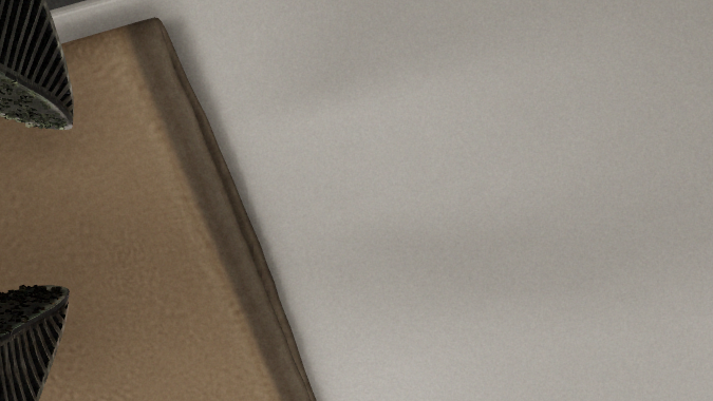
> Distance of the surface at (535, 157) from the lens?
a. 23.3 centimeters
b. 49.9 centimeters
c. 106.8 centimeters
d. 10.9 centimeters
a.
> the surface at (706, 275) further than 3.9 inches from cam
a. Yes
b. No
a.
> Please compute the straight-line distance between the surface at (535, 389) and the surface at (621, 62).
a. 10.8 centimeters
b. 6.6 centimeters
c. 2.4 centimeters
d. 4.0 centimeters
a.
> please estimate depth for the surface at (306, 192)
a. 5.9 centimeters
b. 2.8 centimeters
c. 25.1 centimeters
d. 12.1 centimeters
c.
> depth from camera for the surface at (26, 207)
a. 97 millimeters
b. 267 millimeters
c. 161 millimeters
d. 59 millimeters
b.
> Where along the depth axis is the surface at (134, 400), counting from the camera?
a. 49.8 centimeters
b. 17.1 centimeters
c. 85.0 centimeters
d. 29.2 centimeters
d.
